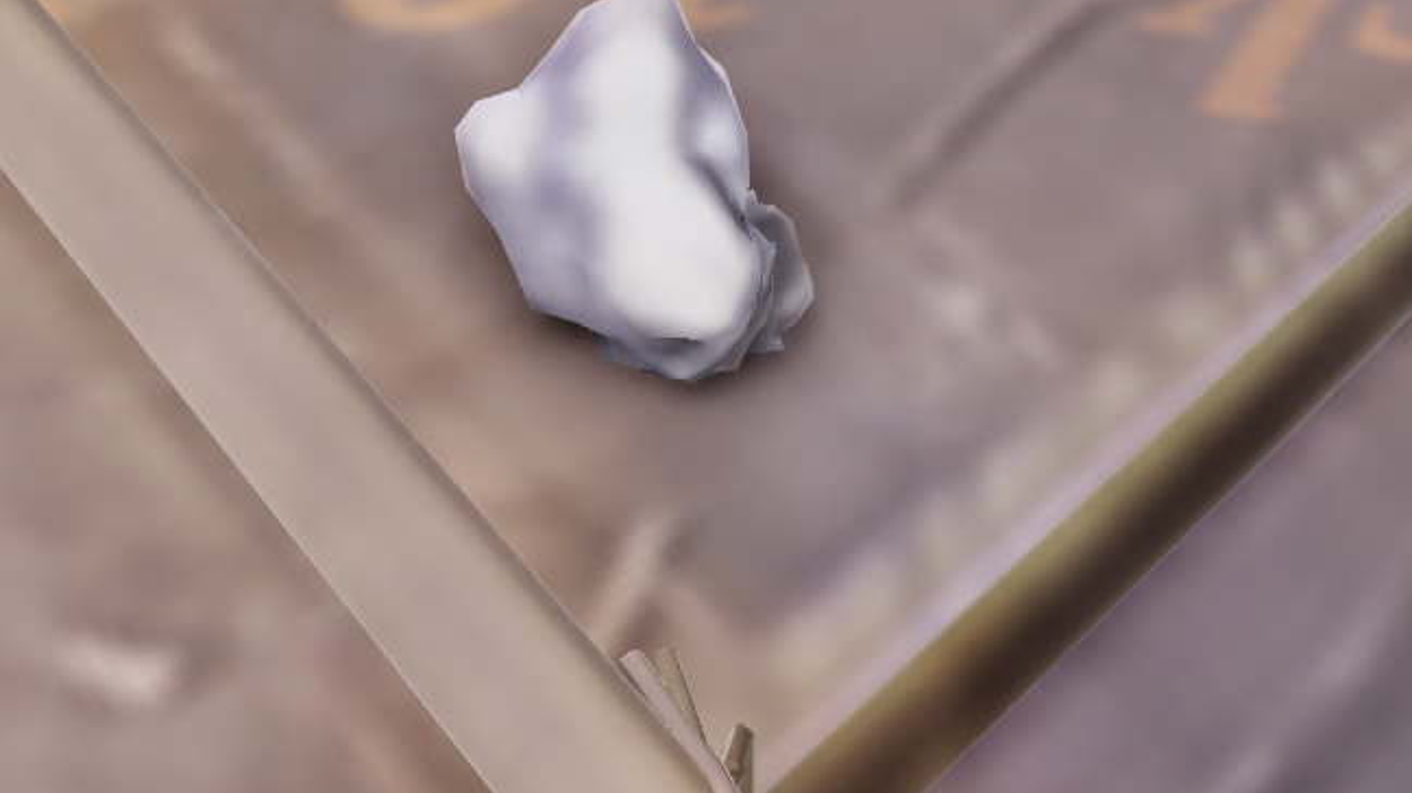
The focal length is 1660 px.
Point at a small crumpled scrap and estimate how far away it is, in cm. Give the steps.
Pixel: (656, 269)
Endpoints: (551, 47), (724, 370)
Span in the image = sqrt((724 - 551)^2 + (370 - 47)^2) = 366 px
True span: about 3.4 cm
Depth = focal length * true span / span in the image = 1660 * 3.4 / 366 = 15.4 cm
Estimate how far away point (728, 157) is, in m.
0.148
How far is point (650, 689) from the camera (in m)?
0.100
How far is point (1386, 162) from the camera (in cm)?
17.6
